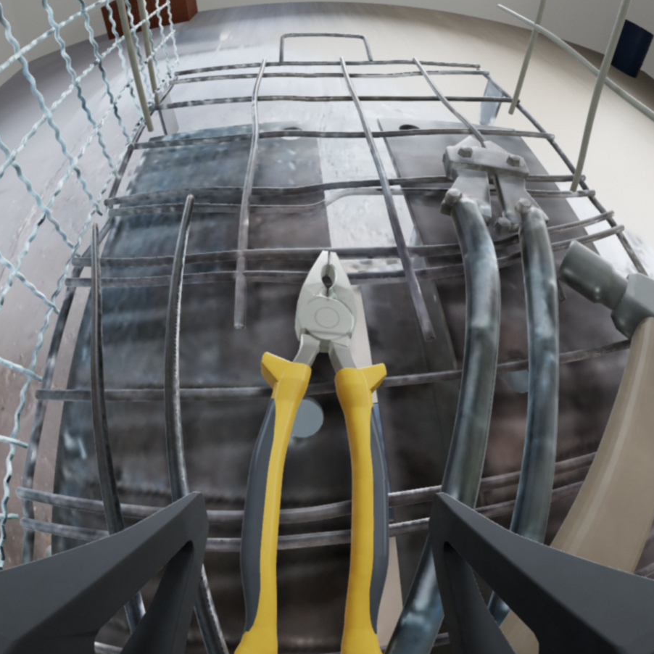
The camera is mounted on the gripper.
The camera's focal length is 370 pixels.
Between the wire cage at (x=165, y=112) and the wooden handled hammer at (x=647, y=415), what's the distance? The distance is about 523 millimeters.
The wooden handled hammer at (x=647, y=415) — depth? It's roughly 122 millimeters from the lens.
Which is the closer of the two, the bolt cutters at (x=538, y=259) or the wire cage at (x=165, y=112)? Going with the bolt cutters.
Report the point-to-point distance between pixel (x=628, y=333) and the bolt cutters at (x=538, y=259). Best guess: 77 millimeters.
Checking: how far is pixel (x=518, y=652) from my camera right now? Roughly 78 millimeters from the viewpoint.
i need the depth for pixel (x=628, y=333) I'd estimate 172 millimeters.
